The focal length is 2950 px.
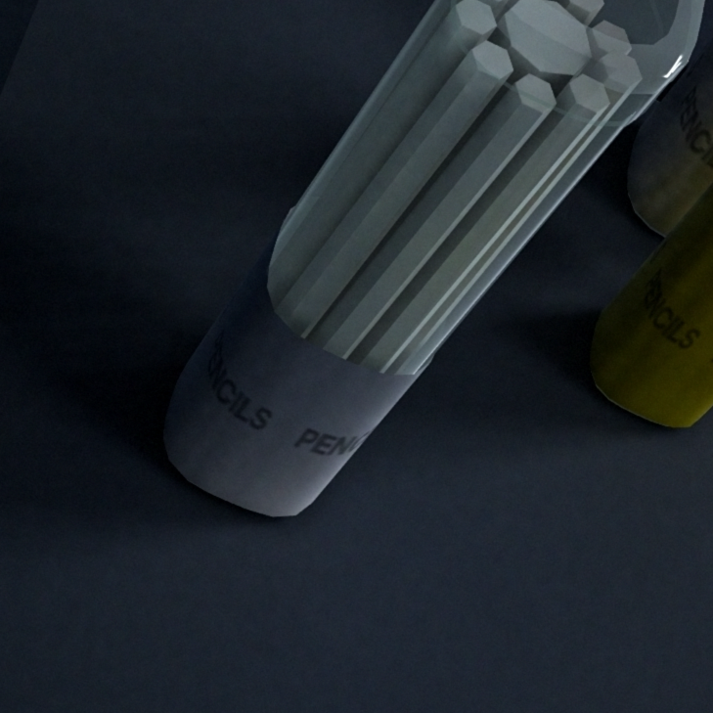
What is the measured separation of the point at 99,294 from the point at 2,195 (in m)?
0.03

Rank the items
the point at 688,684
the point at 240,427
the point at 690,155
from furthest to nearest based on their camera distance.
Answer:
the point at 690,155
the point at 688,684
the point at 240,427

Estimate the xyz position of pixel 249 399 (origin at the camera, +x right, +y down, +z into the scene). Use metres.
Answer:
(-0.021, 0.009, 0.587)

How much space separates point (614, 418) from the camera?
0.67 meters

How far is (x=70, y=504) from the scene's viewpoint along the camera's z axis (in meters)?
0.60

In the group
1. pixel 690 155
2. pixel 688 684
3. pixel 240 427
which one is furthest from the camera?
pixel 690 155

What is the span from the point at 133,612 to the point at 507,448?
0.10 m

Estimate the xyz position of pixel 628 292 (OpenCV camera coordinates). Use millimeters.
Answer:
(62, -14, 668)

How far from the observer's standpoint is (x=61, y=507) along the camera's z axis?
60.1 cm

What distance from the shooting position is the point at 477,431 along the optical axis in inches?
25.80

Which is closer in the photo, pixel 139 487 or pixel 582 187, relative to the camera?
pixel 139 487

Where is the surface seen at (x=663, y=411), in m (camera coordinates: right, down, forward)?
(0.070, 0.012, 0.671)

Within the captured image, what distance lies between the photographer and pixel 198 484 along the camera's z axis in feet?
2.01

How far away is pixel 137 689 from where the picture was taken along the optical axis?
1.923ft

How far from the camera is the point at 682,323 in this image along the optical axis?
64.6 cm

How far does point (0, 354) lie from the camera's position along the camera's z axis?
614 millimetres

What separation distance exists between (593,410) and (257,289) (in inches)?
4.84

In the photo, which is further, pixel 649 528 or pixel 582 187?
pixel 582 187

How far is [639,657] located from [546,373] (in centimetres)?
7.2

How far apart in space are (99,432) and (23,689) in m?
0.06

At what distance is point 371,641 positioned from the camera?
2.016 ft

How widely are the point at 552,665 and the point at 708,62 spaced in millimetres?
151

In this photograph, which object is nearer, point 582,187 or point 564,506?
point 564,506
